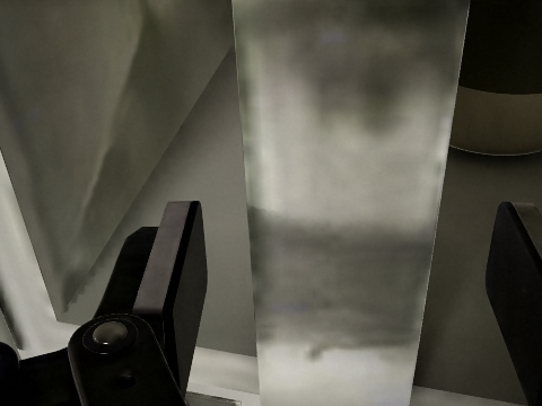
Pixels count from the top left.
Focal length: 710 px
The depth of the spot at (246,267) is 23.7 cm.
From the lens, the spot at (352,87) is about 12.8 cm away.
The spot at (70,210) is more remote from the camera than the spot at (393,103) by 9.1 cm.
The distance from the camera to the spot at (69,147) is 21.4 cm.
